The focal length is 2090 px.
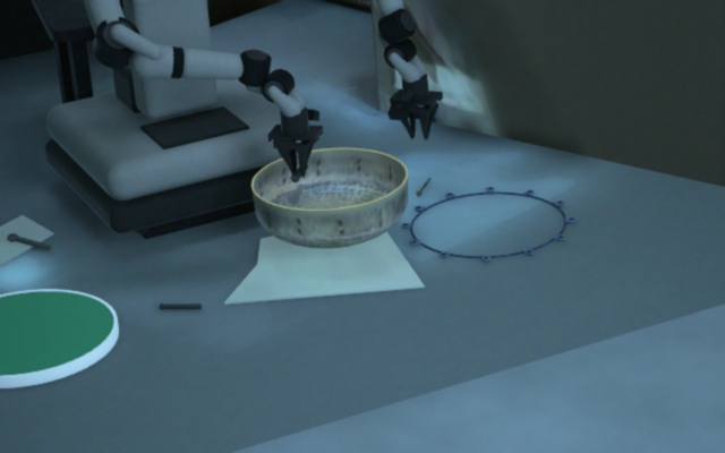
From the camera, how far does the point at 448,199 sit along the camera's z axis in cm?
458.9

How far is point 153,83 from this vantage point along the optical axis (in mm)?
4506

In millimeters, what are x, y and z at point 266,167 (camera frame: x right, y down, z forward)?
(-204, -127, 4451)

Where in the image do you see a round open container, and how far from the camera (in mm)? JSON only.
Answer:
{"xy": [364, 196], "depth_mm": 4511}

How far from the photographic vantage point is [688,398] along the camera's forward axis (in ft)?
12.233

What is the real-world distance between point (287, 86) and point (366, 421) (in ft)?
2.704

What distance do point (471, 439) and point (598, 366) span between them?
342 millimetres

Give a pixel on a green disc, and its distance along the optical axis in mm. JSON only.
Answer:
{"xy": [27, 339], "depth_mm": 4078}

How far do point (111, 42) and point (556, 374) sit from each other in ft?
3.669

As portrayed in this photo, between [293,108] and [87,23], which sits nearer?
[293,108]

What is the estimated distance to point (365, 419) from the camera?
147.35 inches

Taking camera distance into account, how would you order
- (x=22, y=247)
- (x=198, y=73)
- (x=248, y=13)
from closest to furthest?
(x=198, y=73) < (x=22, y=247) < (x=248, y=13)

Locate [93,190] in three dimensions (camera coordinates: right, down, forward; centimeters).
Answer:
(-57.9, -7.7, 449.7)

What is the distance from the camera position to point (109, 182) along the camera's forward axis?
172.59 inches

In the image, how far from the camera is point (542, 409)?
373.0 centimetres

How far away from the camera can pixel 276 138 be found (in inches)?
168.60

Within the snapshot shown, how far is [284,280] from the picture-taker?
427.3 cm

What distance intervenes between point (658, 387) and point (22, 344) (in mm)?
1231

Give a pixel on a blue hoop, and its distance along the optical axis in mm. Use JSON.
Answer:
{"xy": [415, 242], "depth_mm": 4385}

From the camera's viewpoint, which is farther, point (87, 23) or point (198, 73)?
point (87, 23)
